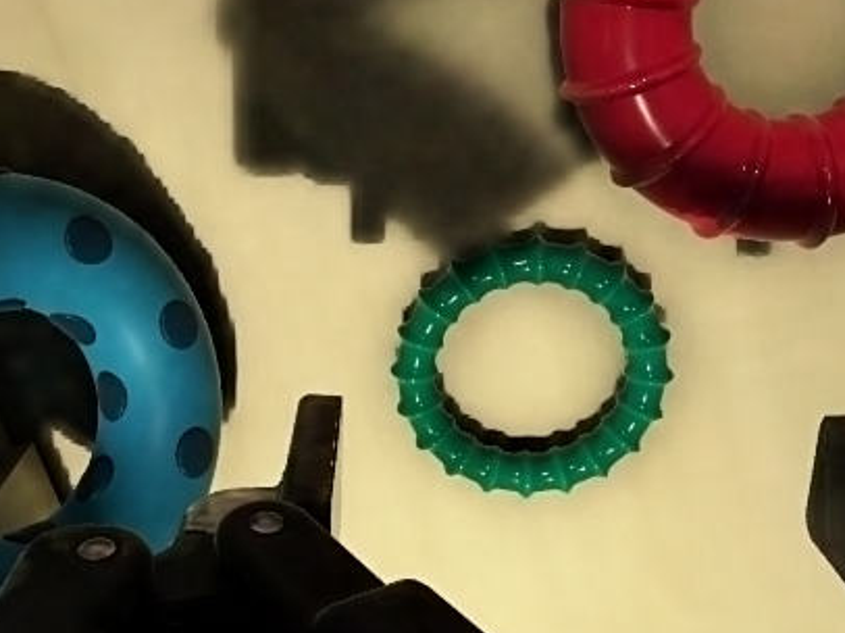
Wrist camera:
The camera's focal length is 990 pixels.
Q: To get my fingers lined up with the red ring at pixel (635, 59), which way and how far do I move sideways, in cm? Tell me briefly.
A: About 1.5 cm to the right, I think.
Q: What left-right shift would put the TCP in line with the dark green ring at pixel (450, 296), in cm? Tell me briefly.
A: Approximately 1.7 cm to the left.
Q: Estimate the sideways and vertical offset of the point at (309, 113) from the gripper's line of sight. In cm, please. Reply in plain English.
A: 4.8 cm to the left and 4.6 cm up, then it's aligned.
Q: My hand camera: how far up or down to the red ring at pixel (635, 59) from my aim, in cm? Tell me briefly.
A: 6.0 cm up relative to the gripper axis.
